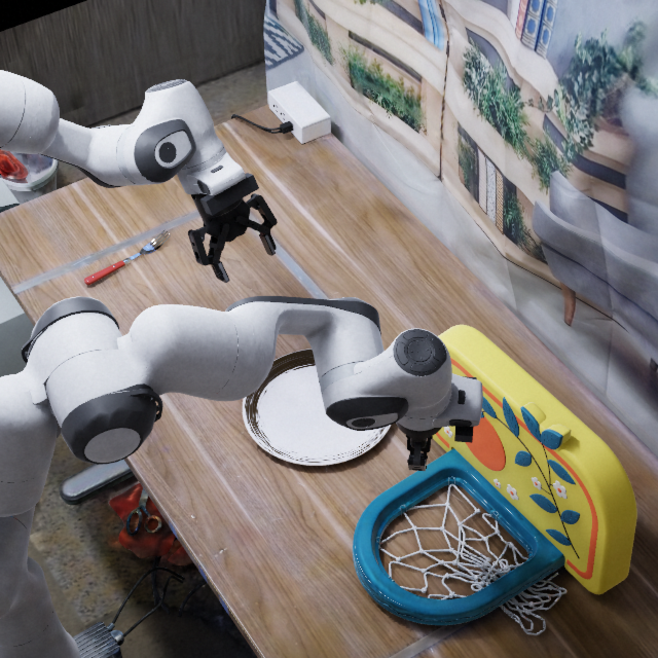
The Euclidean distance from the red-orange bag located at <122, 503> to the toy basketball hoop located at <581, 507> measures 1.56 m.
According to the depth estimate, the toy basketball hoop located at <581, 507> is 2.20 m from the camera.
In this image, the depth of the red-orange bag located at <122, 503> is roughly 3.51 m.
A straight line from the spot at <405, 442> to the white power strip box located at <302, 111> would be 0.85 m long.
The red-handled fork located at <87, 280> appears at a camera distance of 2.81 m.
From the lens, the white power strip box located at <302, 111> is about 3.08 m away.
